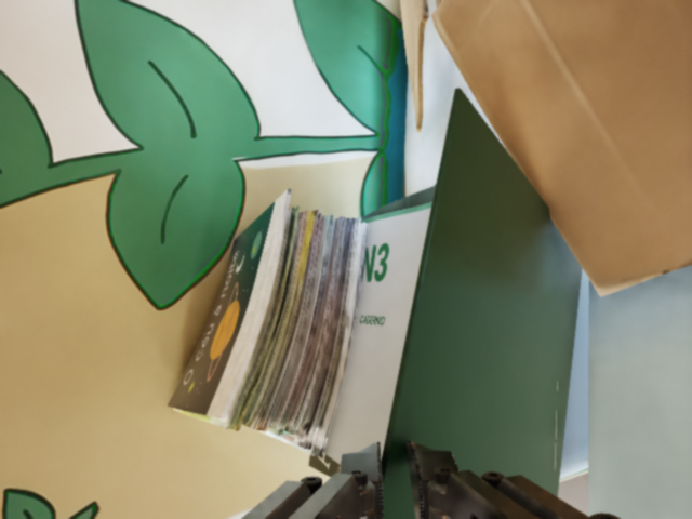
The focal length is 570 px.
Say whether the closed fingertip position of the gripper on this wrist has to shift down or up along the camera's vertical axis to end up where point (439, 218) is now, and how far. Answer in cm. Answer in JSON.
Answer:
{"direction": "up", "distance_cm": 9.4}

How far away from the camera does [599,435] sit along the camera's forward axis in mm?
384

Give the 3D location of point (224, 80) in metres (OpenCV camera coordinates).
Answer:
(-0.150, -0.221, 0.706)

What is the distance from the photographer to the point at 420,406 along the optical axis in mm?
235

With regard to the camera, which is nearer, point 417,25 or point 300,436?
point 417,25

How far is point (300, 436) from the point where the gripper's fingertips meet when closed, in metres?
0.287

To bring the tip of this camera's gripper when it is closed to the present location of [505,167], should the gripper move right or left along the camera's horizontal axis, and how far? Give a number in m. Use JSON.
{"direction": "right", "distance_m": 0.066}

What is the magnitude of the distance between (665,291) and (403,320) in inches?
7.30

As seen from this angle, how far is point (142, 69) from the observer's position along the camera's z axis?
26.27 inches

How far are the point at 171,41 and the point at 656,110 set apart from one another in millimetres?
573

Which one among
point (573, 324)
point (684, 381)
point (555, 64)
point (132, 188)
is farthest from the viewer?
point (132, 188)

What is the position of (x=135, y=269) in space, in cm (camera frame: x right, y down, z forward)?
(-23.7, 1.2, 64.5)

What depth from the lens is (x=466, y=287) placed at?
268 millimetres

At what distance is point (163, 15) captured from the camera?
2.241ft

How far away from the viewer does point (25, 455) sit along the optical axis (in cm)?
58.5

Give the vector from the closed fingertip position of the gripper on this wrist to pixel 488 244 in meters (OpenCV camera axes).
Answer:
(0.052, -0.083, 0.058)

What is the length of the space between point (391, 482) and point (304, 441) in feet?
0.981

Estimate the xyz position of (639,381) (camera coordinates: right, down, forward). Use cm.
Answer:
(18.6, 7.7, 36.1)

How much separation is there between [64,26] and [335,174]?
1.166 feet

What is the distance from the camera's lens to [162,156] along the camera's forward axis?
66.8cm

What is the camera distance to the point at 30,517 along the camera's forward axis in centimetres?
58.3

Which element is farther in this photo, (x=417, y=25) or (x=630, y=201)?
(x=417, y=25)

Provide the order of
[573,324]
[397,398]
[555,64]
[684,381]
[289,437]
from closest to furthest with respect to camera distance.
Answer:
1. [397,398]
2. [555,64]
3. [684,381]
4. [573,324]
5. [289,437]

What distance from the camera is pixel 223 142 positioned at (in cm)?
69.9

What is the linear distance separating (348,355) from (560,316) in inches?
8.23

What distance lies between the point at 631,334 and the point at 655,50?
182 millimetres

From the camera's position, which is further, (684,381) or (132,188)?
(132,188)
